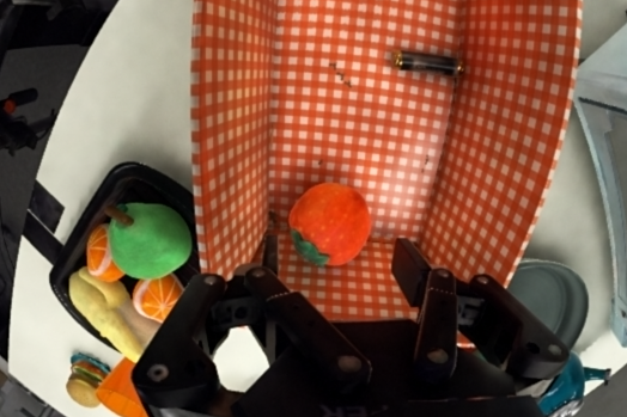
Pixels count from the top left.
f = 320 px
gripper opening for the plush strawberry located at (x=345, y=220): 5.3 centimetres
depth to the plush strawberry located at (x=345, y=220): 19.5 centimetres
